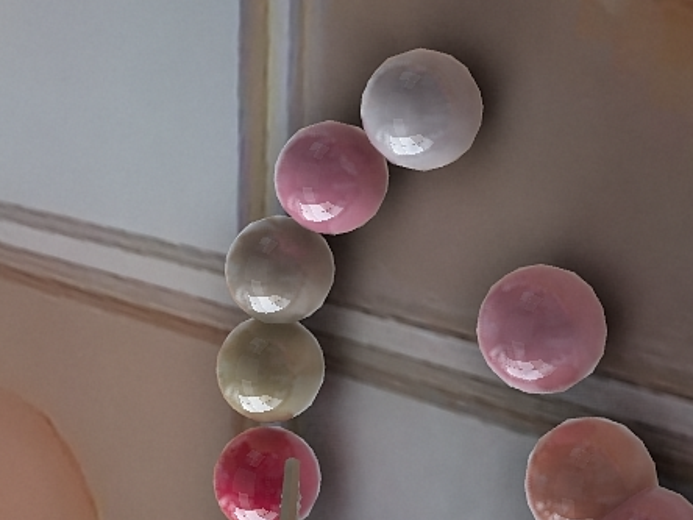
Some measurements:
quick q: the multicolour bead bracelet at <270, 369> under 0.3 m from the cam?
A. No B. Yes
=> B. Yes
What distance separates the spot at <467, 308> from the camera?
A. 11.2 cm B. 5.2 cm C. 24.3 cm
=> A. 11.2 cm
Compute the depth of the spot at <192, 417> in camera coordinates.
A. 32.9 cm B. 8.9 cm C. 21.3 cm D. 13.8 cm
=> D. 13.8 cm
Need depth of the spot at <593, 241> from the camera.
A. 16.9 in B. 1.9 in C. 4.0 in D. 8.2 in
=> C. 4.0 in
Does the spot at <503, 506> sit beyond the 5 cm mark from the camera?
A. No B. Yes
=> B. Yes
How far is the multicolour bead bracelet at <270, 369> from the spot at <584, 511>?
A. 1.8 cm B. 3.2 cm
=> B. 3.2 cm
